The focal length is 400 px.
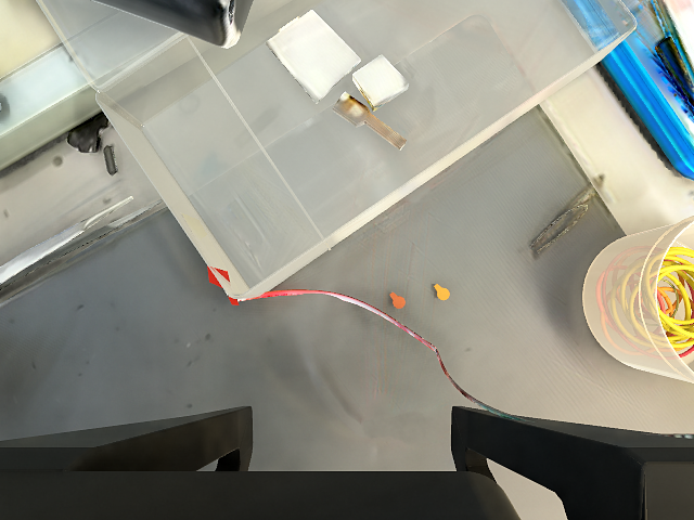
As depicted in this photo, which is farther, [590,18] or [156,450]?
[590,18]

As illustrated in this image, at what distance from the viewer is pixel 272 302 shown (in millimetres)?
189

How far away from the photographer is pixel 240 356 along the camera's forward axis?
18.7 centimetres

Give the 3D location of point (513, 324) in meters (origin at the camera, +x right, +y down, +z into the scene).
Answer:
(0.077, 0.030, 0.186)

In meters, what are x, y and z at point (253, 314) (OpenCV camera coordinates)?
(-0.044, 0.025, 0.188)

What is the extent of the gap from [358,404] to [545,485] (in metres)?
0.121

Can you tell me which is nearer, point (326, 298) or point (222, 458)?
point (222, 458)

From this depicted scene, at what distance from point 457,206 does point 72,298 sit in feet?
0.612

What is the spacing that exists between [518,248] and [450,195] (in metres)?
0.040

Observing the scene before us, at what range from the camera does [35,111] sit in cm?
17.7

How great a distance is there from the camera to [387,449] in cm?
18.2

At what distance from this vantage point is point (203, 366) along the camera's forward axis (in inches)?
7.35

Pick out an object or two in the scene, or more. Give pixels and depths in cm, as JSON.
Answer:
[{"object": "white rectangular block", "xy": [306, 49], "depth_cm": 19.3}, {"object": "thin red strand", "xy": [389, 319], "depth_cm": 17.0}, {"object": "small flex cable", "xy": [347, 106], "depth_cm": 18.8}, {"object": "small white block", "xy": [381, 86], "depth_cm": 18.7}]

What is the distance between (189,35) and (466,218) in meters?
0.143

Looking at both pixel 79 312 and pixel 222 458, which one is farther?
pixel 79 312

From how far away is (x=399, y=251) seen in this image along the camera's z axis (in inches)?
7.46

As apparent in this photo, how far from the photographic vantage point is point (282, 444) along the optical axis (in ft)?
0.601

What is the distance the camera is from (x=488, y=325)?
0.186 metres
